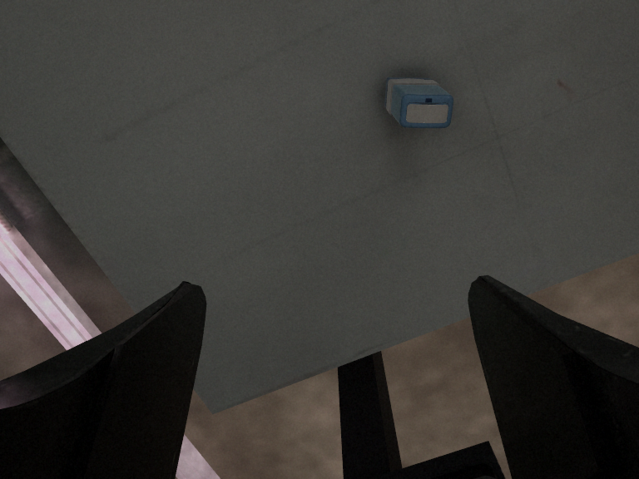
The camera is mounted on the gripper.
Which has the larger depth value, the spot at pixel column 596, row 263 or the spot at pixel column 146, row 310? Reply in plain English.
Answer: Comparing how far the spot at pixel column 596, row 263 and the spot at pixel column 146, row 310 are from the camera, the farther is the spot at pixel column 596, row 263.
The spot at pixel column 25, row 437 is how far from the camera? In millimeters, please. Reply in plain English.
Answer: Measured from the camera, the spot at pixel column 25, row 437 is 72 mm away.
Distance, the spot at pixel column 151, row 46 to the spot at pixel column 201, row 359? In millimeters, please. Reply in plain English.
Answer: The estimated distance from the spot at pixel column 201, row 359 to the spot at pixel column 151, row 46 is 201 mm.
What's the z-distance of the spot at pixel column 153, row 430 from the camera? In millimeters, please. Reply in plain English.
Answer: In this image, the depth of the spot at pixel column 153, row 430 is roughly 112 mm.
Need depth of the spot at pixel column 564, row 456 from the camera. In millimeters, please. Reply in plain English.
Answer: The spot at pixel column 564, row 456 has a depth from the camera of 92 mm.
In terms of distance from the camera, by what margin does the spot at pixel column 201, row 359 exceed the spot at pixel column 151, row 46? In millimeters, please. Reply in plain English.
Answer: How much farther the spot at pixel column 201, row 359 is than the spot at pixel column 151, row 46 from the camera: 86 mm.
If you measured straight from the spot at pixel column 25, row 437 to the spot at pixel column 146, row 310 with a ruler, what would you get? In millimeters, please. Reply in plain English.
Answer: The spot at pixel column 25, row 437 and the spot at pixel column 146, row 310 sit about 53 mm from each other.
